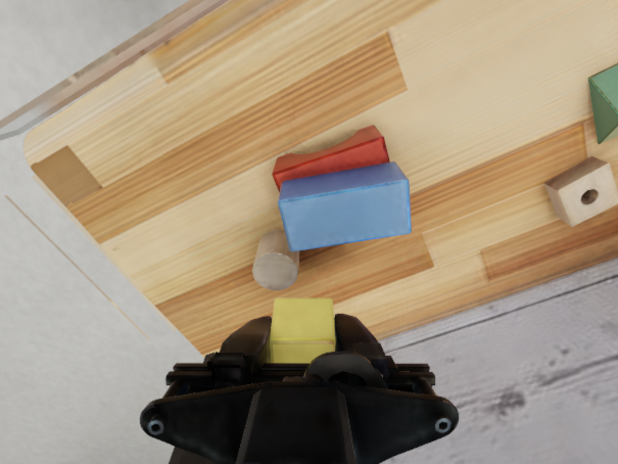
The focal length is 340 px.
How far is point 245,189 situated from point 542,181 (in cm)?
18.5

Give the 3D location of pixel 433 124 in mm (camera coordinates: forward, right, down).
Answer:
(196, 72, -62)

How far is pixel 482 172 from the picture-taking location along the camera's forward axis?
0.210 metres

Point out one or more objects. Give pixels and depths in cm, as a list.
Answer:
- wooden square block [597, 195]: 20.2 cm
- blue block [385, 213]: 15.9 cm
- cylinder [275, 263]: 20.7 cm
- red arch block [346, 154]: 17.4 cm

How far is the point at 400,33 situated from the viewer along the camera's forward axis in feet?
0.573

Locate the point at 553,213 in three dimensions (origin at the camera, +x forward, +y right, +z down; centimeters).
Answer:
(22.3, 15.9, -1.2)

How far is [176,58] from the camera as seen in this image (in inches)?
7.12

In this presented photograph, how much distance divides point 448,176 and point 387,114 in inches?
2.18

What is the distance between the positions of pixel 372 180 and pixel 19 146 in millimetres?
901

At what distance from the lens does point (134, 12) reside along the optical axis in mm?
627

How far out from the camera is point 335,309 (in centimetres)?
26.3

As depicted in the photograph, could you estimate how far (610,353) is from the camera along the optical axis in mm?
194

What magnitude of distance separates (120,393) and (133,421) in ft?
0.493

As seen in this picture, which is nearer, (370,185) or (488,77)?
(370,185)

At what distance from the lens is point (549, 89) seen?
187 millimetres

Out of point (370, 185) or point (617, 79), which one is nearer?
point (370, 185)

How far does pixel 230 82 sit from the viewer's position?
0.186m
